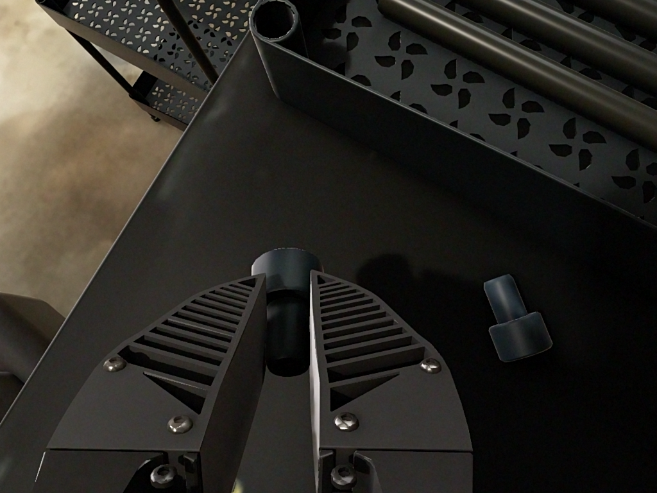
the dark stepped cylinder @ (502, 291) horizontal offset from tool tip (millimeters; positive means right):
+77
sideways and up-down end effector shift to the metallic grey pole @ (457, 26) (millimeters; count right and down as positive):
[+64, -70]
end effector advance needed to reach the metallic grey pole @ (457, 26) (millimeters):
125
